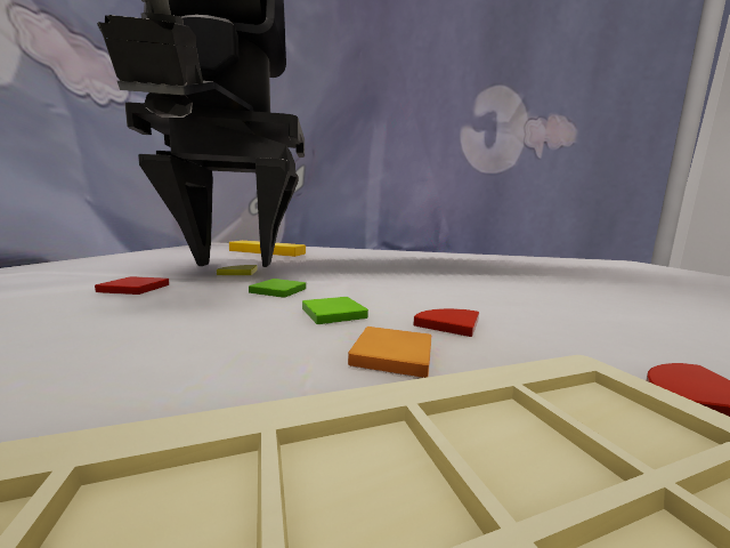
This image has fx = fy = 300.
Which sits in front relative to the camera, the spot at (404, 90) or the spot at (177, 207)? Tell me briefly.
The spot at (177, 207) is nearer the lens.
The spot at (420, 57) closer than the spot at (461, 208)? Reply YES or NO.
YES
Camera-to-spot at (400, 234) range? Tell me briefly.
The spot at (400, 234) sits about 0.520 m away.
